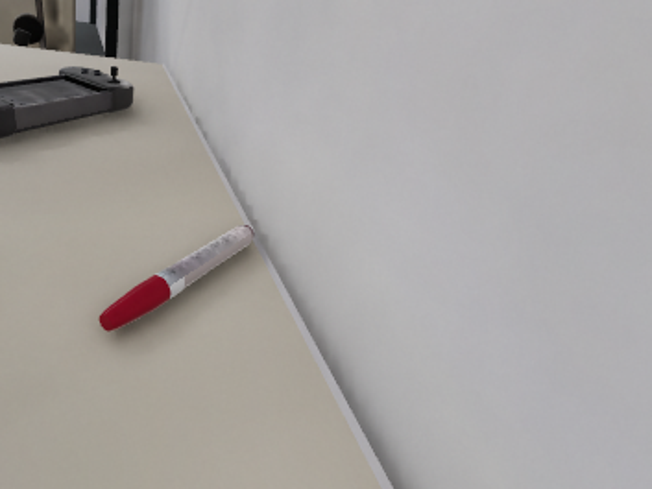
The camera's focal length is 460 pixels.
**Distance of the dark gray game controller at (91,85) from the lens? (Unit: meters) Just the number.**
0.460

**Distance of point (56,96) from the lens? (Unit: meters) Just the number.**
0.416

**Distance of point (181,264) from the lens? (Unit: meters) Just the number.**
0.263

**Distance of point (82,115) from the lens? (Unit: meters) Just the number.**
0.434

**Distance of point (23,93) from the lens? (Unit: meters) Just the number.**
0.402

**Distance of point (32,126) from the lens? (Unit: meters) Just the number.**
0.380

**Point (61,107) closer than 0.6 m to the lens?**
yes

